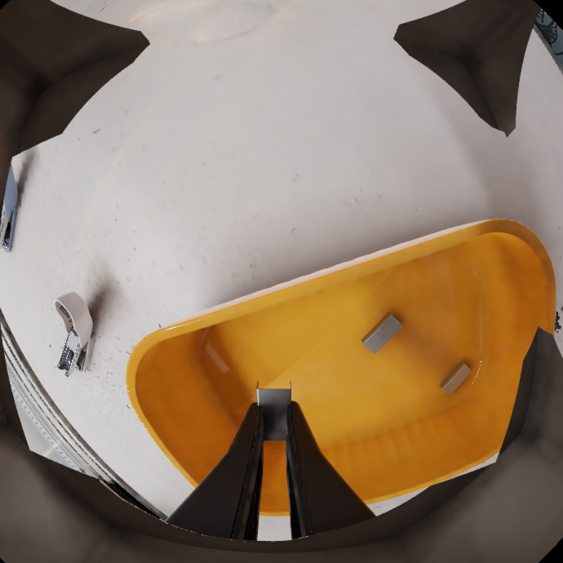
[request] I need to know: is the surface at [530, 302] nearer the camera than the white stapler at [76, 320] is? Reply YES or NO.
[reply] YES.
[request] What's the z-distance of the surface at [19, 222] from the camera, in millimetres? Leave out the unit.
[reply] 178
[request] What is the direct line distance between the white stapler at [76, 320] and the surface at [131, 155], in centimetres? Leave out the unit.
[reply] 12.6
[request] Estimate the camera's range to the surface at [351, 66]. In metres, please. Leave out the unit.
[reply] 0.129
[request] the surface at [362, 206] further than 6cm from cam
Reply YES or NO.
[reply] YES.
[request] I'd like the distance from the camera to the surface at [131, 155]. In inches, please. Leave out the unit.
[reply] 6.1
